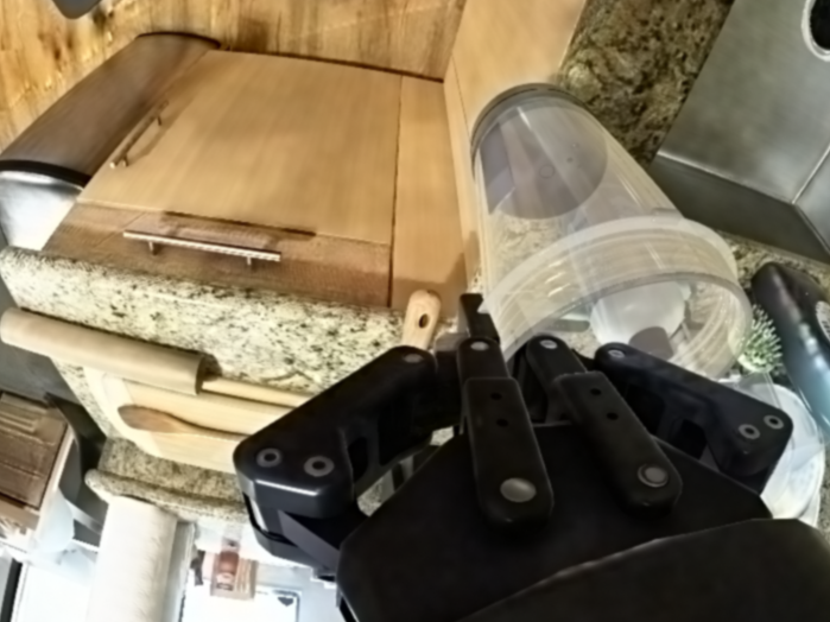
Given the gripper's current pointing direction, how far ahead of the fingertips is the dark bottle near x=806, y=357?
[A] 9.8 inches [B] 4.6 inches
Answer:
B
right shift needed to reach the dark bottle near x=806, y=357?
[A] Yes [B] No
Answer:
A
